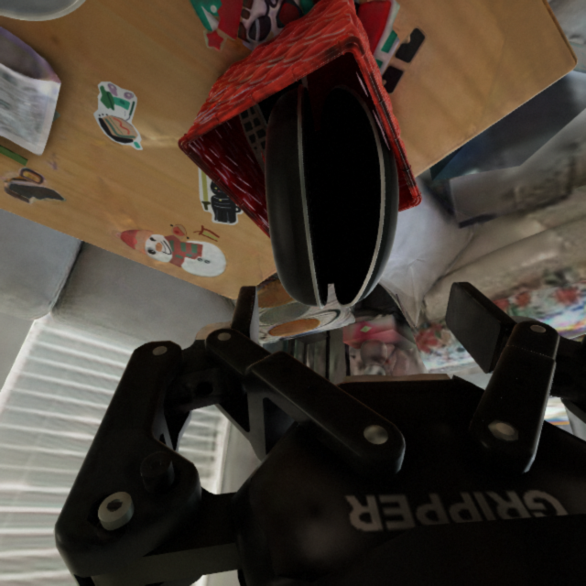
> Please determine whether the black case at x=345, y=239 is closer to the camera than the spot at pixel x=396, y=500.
No
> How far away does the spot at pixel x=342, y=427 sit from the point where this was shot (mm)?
The spot at pixel x=342, y=427 sits about 71 millimeters away.
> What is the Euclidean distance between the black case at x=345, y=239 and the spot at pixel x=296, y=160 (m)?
roughly 0.073 meters
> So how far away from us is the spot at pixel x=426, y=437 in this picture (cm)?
Maybe 7.7 centimeters.
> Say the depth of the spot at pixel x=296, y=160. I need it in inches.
8.3 inches from the camera.
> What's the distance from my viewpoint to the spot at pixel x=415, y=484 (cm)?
It's 6.6 centimeters away.
